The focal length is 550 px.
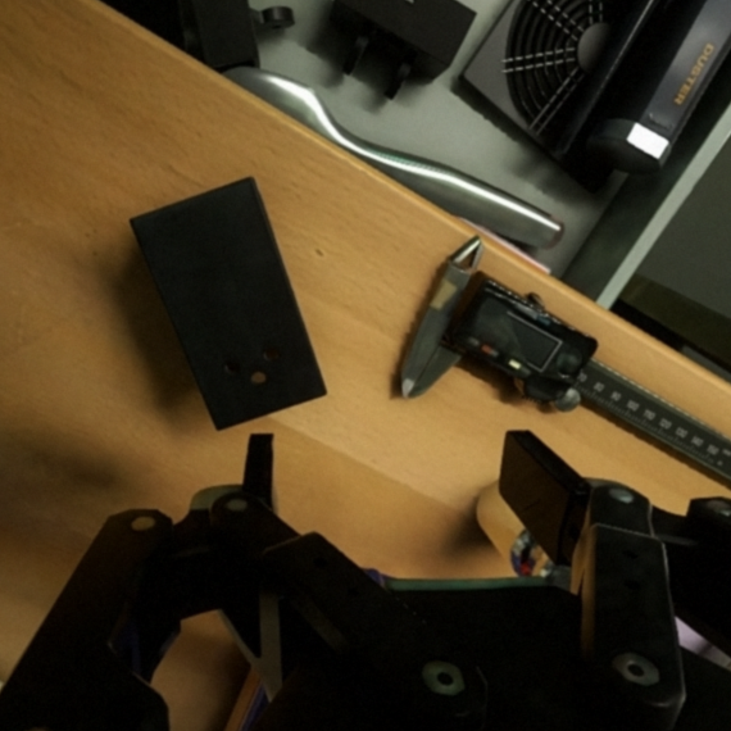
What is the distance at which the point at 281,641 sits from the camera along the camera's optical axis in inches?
3.65

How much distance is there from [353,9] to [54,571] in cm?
34.0

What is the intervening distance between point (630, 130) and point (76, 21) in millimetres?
294

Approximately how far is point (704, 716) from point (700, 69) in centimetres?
36.6

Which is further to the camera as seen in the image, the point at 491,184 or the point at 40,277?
the point at 491,184

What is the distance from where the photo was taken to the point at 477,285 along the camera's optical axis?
0.239 meters

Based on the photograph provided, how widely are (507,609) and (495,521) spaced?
0.174m

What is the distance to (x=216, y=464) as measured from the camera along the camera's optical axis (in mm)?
253

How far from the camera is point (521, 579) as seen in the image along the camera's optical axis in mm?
101

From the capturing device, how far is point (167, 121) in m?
0.213

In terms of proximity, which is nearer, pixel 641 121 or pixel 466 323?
pixel 466 323

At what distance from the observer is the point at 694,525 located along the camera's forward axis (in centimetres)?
12.3

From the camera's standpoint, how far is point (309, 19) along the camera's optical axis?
34.6cm

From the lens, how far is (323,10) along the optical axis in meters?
0.346

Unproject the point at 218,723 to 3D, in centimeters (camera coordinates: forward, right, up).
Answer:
(29.3, -8.3, -20.0)

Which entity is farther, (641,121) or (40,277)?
(641,121)

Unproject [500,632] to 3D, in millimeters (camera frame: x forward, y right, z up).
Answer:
(87, 20, -42)
